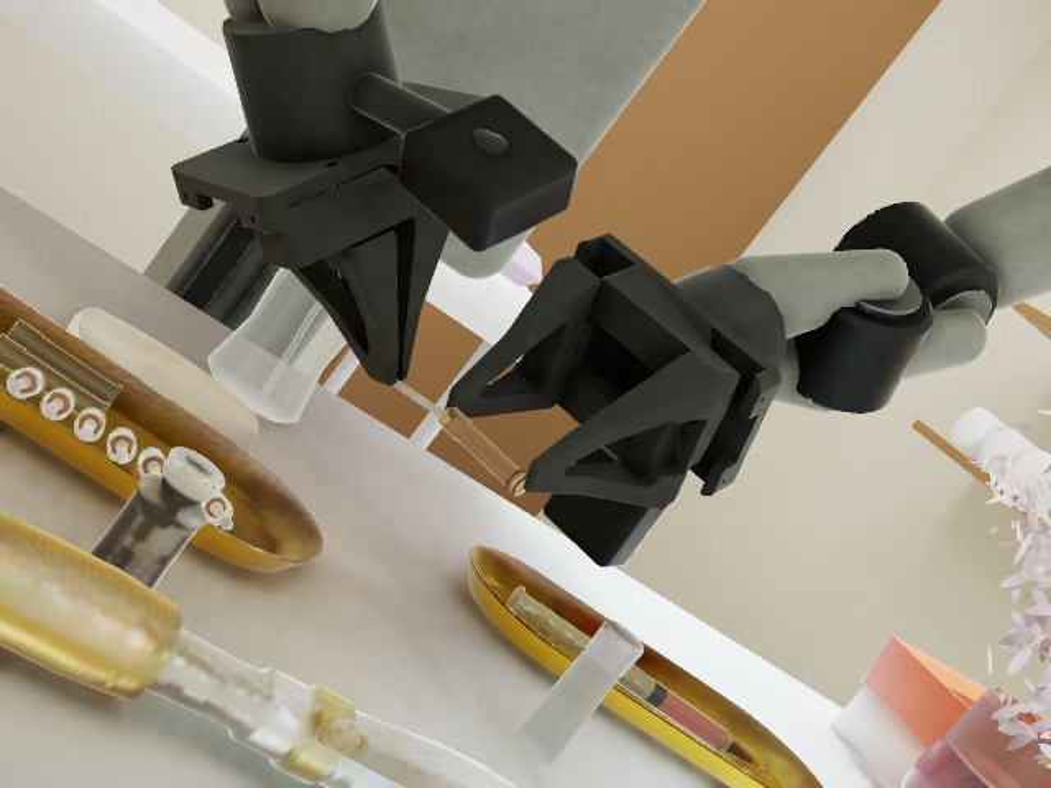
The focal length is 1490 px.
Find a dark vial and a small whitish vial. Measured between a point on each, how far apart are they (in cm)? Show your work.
Dark vial: pixel (143, 526), depth: about 40.4 cm
Small whitish vial: pixel (547, 714), depth: about 52.9 cm
Gap across the image: about 13.6 cm
Depth gap = 52.9 - 40.4 = 12.5 cm
Total distance = sqrt(gap across the image^2 + depth gap^2) = sqrt(13.6^2 + 12.5^2) = 18.5 cm
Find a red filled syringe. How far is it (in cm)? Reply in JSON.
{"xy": [693, 718], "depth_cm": 66.8}
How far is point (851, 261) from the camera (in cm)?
63.0
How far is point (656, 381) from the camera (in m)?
0.55
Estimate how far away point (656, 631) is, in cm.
81.1
